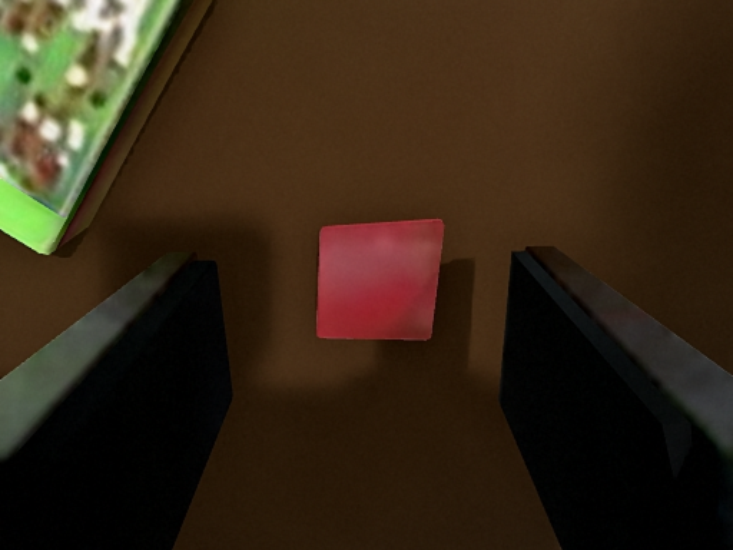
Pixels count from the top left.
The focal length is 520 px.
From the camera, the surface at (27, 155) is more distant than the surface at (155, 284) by 1.0 inches.
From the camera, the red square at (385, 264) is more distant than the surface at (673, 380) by 2.1 inches.
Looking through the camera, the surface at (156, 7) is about 3.1 inches away.
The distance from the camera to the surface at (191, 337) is 2.4 inches.
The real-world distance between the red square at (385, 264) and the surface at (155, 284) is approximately 1.7 inches.
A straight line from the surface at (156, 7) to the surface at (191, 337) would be 2.1 inches long.
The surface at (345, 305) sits 3.9 inches from the camera.
